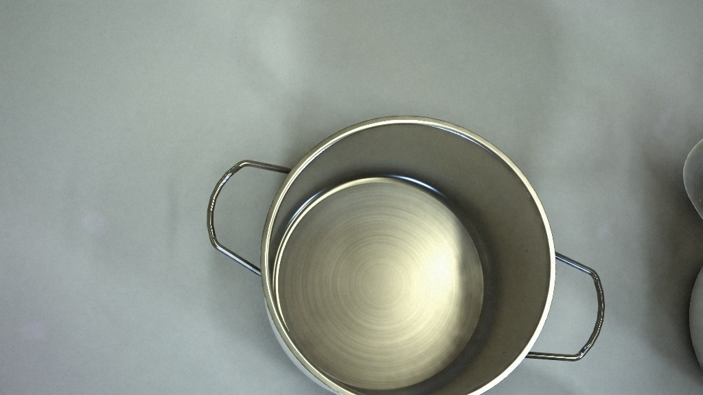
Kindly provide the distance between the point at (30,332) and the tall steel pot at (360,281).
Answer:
around 0.123 meters
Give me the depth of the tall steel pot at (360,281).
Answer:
around 0.412 meters
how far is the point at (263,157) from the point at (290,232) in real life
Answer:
around 0.031 meters
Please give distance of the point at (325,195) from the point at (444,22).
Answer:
around 0.087 meters
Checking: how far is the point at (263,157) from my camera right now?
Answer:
around 0.418 meters
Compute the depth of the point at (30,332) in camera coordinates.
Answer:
around 0.396 meters
